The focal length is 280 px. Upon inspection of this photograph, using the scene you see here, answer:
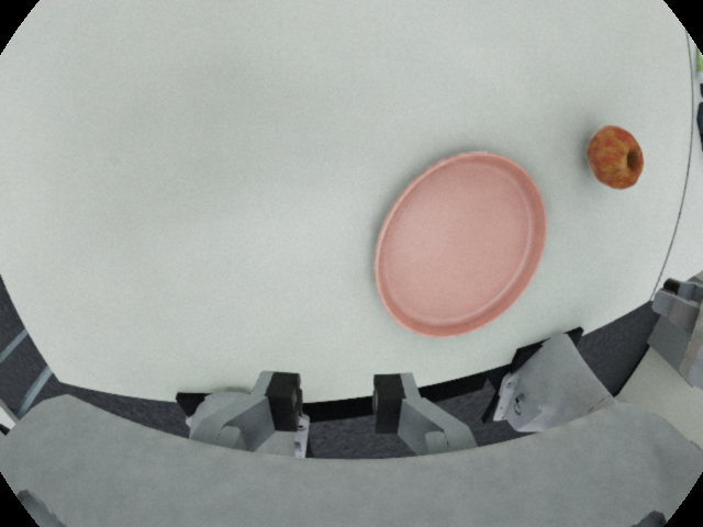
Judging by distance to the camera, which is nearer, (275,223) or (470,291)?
(275,223)

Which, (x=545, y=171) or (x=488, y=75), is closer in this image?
(x=488, y=75)

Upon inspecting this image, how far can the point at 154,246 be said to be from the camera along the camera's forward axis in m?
0.219

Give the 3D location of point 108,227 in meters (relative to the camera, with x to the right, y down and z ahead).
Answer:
(-0.237, -0.035, 0.201)

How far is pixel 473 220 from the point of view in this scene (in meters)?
0.254

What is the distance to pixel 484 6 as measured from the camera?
0.532 feet

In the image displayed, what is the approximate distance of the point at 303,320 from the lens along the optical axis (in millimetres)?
280

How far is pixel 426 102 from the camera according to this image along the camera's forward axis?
0.668 ft

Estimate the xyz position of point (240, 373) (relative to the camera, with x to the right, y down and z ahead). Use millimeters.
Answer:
(-134, 132, 302)

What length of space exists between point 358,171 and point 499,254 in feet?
0.579

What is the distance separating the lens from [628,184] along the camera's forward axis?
0.196m

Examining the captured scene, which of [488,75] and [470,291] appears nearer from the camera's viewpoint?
[488,75]

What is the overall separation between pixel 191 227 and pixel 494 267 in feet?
1.012

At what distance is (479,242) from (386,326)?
13.4cm

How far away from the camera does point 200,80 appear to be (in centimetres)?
16.7

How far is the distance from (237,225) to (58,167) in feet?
0.715

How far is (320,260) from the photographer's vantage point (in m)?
0.253
